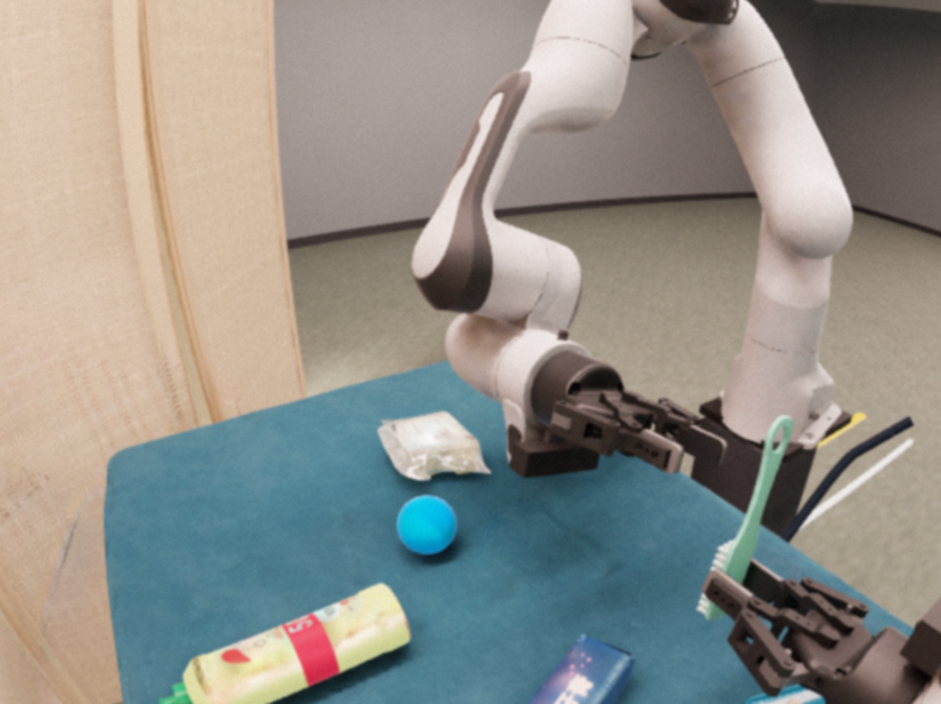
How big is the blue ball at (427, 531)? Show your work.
Actual size ≈ 6.2 cm
Edges: (427, 495), (427, 554)
Size in the image = 554 − 495 = 59 px
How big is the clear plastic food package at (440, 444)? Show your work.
Actual size ≈ 11.9 cm
Edges: (386, 451), (478, 440)
Size in the image = √((478 − 386)² + (451 − 440)²) = 93 px
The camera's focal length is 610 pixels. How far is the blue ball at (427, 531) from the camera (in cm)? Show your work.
Distance = focal length × actual size ÷ size in the image = 610 × 6.2 ÷ 59 = 64.1 cm
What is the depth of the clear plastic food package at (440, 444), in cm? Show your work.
Distance = focal length × actual size ÷ size in the image = 610 × 11.9 ÷ 93 = 78.1 cm
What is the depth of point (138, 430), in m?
0.891
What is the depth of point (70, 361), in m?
0.788
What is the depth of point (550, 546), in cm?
65.4
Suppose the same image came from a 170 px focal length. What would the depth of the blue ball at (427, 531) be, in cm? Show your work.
Distance = focal length × actual size ÷ size in the image = 170 × 6.2 ÷ 59 = 17.9 cm
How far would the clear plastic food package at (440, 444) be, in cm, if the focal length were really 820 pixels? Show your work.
Distance = focal length × actual size ÷ size in the image = 820 × 11.9 ÷ 93 = 104.9 cm
